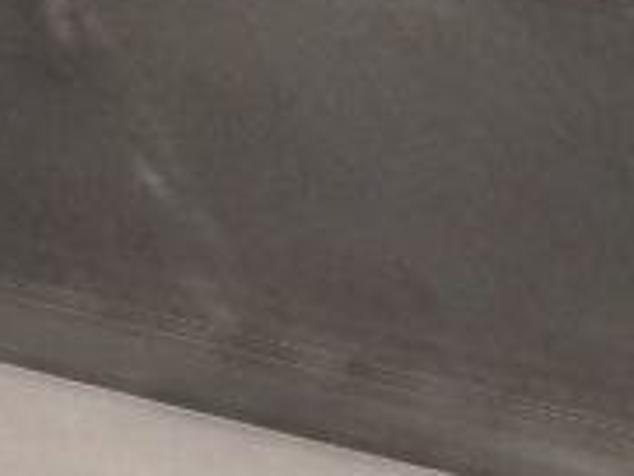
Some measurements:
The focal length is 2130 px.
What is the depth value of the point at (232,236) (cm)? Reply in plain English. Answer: Estimated at 24.0 centimeters.
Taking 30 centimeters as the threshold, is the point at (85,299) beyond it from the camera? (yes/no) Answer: No.
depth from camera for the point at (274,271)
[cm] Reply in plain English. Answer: The camera is 23.6 centimeters from the point at (274,271).
